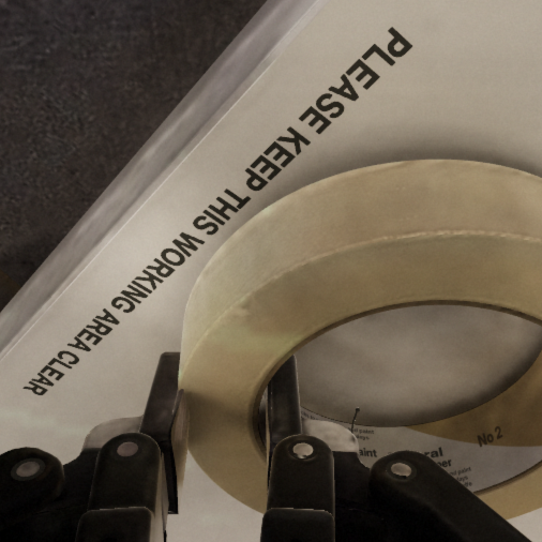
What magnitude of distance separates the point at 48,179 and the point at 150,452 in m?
0.986

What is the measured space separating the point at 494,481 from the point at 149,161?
0.124m

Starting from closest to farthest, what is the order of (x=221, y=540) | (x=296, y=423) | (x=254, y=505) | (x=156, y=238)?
(x=296, y=423) → (x=156, y=238) → (x=254, y=505) → (x=221, y=540)

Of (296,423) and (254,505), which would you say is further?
(254,505)

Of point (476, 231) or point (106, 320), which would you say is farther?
point (106, 320)

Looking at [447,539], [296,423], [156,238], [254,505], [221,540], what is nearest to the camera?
[447,539]

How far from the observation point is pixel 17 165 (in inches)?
41.61

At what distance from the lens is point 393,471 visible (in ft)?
0.466

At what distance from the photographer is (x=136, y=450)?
0.146 m

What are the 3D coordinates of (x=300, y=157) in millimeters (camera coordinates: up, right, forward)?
(26, 7, 170)

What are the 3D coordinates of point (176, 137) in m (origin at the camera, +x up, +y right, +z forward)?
(0.032, -0.023, 0.180)

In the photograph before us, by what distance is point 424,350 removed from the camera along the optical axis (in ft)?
0.696

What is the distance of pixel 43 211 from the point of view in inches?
43.73

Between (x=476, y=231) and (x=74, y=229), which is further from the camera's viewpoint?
(x=74, y=229)

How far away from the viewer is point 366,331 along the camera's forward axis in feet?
0.680

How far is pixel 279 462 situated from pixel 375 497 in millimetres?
19

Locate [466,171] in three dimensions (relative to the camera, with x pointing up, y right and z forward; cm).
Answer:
(2.1, 4.1, 15.7)

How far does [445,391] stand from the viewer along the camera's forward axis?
8.81 inches

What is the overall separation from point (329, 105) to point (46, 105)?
906 mm

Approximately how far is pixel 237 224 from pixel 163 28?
2.617 feet

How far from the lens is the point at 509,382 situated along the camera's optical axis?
0.221 m

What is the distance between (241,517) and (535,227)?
0.172m

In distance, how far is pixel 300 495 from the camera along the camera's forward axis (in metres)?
0.135
